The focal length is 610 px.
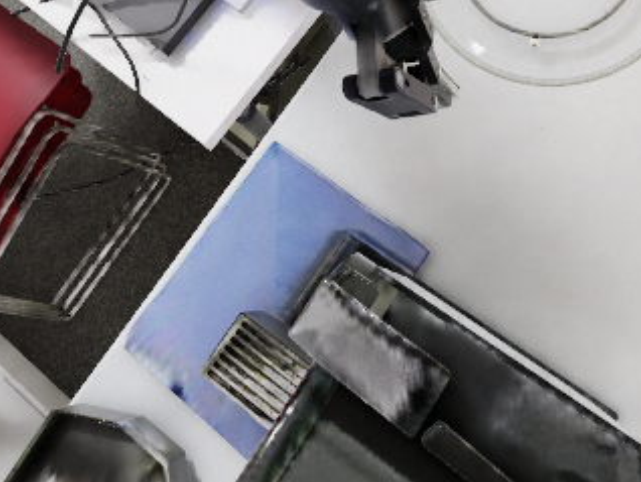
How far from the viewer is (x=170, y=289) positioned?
639 millimetres

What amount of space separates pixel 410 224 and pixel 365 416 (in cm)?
27.4

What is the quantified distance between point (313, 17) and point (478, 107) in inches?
12.67

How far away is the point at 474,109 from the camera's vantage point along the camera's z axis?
1.966 ft

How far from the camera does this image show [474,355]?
0.355m

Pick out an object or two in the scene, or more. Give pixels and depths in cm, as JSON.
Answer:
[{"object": "black coffee machine", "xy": [537, 476], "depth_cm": 34.4}, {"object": "blue mat", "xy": [244, 245], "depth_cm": 62.8}]

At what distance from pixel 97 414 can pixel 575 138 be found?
52.1 cm

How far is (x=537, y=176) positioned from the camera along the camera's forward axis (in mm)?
583

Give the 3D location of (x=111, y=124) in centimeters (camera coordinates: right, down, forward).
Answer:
(-56.7, -32.5, 167.3)

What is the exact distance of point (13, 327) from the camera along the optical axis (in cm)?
167.5

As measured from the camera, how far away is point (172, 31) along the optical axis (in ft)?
2.630

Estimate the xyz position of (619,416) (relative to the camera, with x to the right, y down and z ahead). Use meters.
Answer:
(0.262, 0.149, 0.557)

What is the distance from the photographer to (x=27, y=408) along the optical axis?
150.9cm

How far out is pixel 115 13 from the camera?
0.820 metres
